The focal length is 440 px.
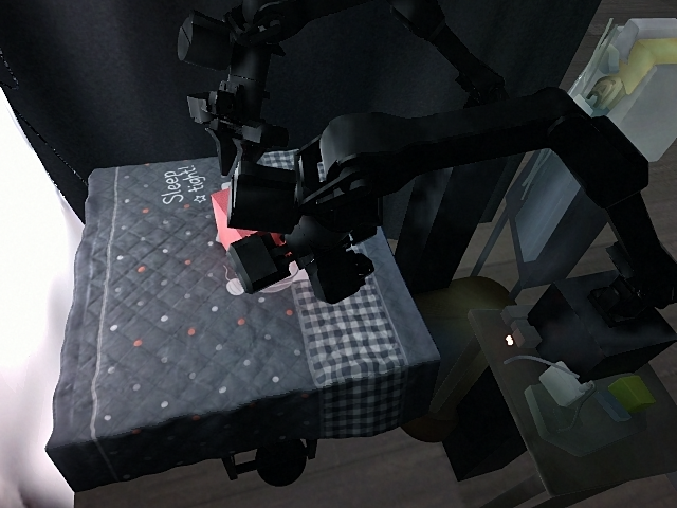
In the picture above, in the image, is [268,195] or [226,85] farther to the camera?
[226,85]

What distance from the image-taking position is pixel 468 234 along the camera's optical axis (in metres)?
1.197

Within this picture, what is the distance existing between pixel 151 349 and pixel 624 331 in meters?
0.697

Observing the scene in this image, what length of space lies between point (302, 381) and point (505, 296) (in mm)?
989

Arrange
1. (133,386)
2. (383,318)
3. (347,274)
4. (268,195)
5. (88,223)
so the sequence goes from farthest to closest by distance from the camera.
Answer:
(88,223)
(383,318)
(133,386)
(347,274)
(268,195)

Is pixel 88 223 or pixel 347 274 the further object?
pixel 88 223

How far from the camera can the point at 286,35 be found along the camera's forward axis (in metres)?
0.631

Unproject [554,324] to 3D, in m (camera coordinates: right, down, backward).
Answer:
(0.365, 0.119, -0.737)

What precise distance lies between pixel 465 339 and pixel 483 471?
355 millimetres

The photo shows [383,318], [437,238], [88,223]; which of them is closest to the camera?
[383,318]

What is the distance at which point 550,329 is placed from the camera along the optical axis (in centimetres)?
74.9

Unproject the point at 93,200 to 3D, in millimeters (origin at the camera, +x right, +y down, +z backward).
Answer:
(-420, -92, -749)

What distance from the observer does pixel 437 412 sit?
1.142 meters

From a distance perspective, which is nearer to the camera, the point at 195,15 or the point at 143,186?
the point at 195,15

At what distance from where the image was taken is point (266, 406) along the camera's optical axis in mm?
570

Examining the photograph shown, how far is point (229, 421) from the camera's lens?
0.561 metres

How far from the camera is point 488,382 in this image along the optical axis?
3.195 ft

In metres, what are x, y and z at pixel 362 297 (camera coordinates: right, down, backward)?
(0.037, 0.067, -0.671)

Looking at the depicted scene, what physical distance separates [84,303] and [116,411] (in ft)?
0.586

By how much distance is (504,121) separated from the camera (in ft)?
1.230

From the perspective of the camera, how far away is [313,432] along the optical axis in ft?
2.075

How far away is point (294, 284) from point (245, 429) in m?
0.216

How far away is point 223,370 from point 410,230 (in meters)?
0.805
